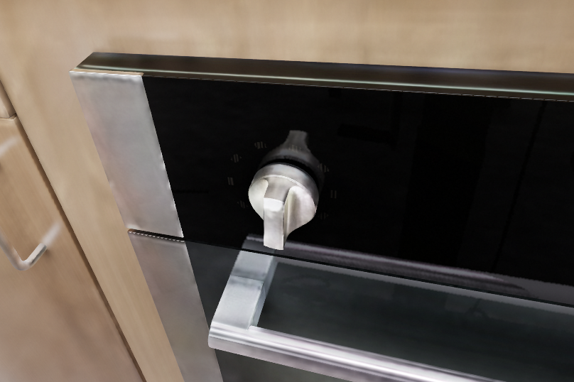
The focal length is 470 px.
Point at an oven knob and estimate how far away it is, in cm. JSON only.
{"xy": [295, 192], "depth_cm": 23.2}
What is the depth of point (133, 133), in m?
0.262
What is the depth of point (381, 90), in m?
0.201
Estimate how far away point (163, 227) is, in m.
0.308
